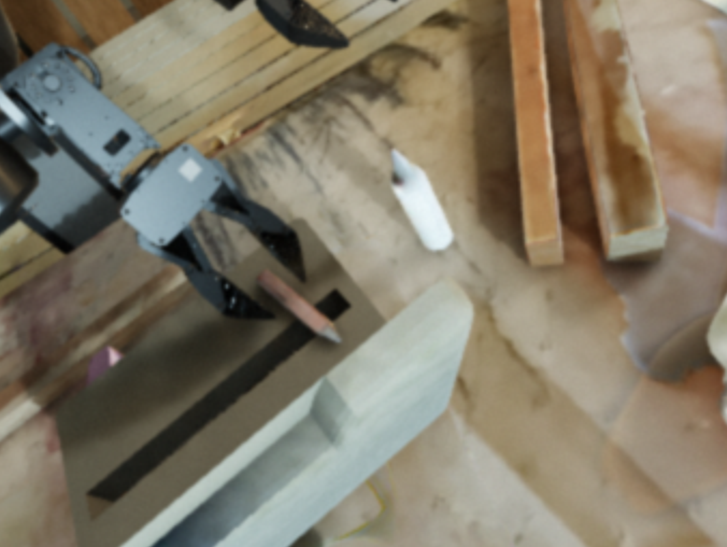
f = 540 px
how far away is the reddish-brown wooden strip at [538, 235] from the camera in this shot
[cm] -> roughly 50.9cm
what depth is the spot at pixel [510, 511] at
[cm] -> roughly 44.3cm
Given the pinkish pencil at [328, 332] and the spot at pixel [560, 149], return the one farther from the camera. -> the spot at pixel [560, 149]
Is the brown wooden beam at [622, 160] at less than 70cm from the camera? -> yes
The reddish-brown wooden strip at [538, 235] to the pinkish pencil at [328, 332], how far? [cm] -> roughly 21.2cm
What distance separates the spot at pixel [338, 408] from the camera? [cm] -> roughly 21.2cm
Estimate how far from the lens the spot at pixel [229, 416] is. [cm] -> roughly 47.9cm
